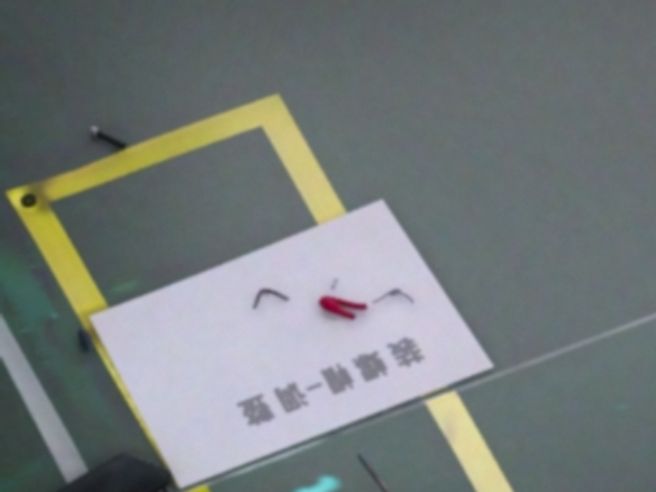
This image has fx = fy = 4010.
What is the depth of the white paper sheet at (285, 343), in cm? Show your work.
Physical span ≈ 20.8 cm
Endpoints: (134, 404), (438, 282)
Apparent span = √((438 − 134)² + (404 − 282)²) = 328 px
Distance from the camera = focal length × physical span ÷ apparent span = 4010 × 20.8 ÷ 328 = 254.3 cm
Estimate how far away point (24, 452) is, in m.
2.47
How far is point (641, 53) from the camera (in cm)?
264.4
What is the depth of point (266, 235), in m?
2.56
